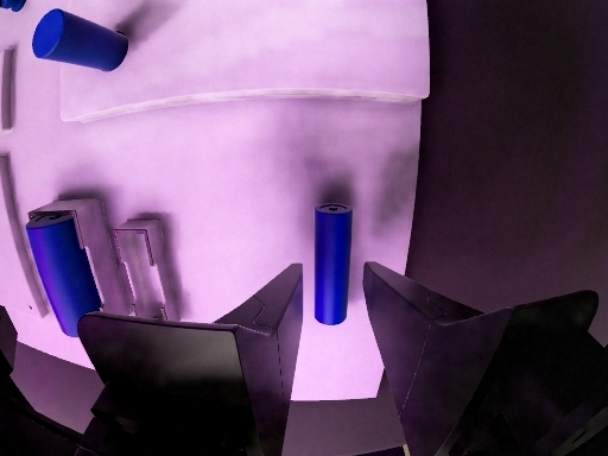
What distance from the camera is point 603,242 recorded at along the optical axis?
0.127 meters

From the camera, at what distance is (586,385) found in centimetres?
2.3

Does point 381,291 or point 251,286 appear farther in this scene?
point 251,286

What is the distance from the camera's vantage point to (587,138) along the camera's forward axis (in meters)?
0.104

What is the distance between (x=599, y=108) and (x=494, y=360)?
0.191 meters

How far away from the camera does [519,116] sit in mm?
104

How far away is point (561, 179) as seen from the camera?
0.113 meters

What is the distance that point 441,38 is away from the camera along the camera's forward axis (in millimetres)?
94

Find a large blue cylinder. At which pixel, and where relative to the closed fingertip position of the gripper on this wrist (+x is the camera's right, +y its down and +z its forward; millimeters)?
(51,259), offset (-119, -5, -20)

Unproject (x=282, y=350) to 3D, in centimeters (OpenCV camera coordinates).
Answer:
(-0.5, 2.8, 6.1)

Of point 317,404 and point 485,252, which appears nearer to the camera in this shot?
point 485,252

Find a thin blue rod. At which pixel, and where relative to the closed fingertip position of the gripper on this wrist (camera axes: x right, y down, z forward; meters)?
[335,303], offset (0.001, 0.012, 0.004)

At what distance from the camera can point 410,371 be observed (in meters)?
0.063

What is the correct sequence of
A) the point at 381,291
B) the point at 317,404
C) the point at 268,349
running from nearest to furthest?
the point at 268,349 → the point at 381,291 → the point at 317,404

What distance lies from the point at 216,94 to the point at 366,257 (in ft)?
0.289

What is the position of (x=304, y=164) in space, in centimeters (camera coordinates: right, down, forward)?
(0.0, -2.4, 10.8)

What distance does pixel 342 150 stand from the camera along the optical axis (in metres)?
0.106

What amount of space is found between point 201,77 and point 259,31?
0.99 inches

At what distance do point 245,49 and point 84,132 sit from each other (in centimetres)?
8.6
